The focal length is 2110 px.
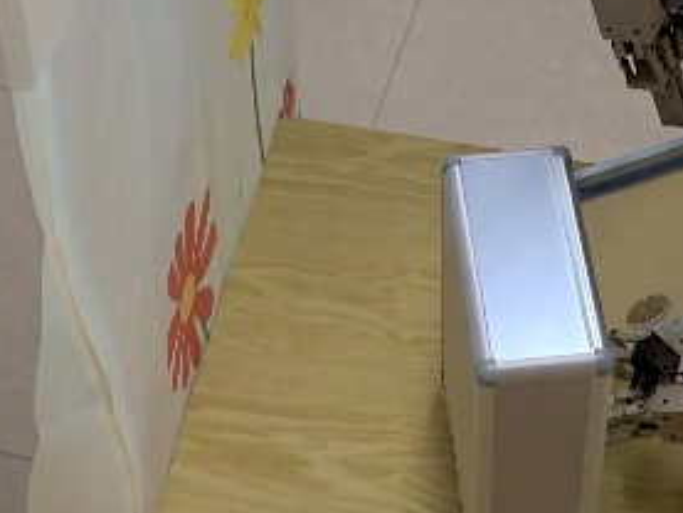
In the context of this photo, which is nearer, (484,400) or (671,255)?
(484,400)

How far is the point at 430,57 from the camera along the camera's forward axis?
3.118 m

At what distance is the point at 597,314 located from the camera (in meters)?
1.499

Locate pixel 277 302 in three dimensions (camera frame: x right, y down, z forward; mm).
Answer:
(-57, 40, 1870)

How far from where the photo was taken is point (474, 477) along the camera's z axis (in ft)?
5.162

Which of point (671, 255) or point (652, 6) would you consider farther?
point (671, 255)

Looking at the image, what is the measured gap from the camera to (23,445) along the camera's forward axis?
2.684 metres

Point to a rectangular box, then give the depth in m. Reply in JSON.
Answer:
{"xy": [541, 450], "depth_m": 1.542}

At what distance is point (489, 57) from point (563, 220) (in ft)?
5.216

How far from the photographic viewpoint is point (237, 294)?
187.6 centimetres

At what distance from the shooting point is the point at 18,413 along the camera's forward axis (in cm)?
271.6

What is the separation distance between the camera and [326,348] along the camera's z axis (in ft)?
6.025

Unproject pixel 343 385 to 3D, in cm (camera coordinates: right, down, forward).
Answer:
(0.2, 11.1, 181.1)

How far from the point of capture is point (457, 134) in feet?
9.905

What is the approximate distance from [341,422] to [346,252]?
18.7 cm

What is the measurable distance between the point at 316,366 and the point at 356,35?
4.563 ft

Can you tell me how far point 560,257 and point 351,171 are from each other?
0.471m
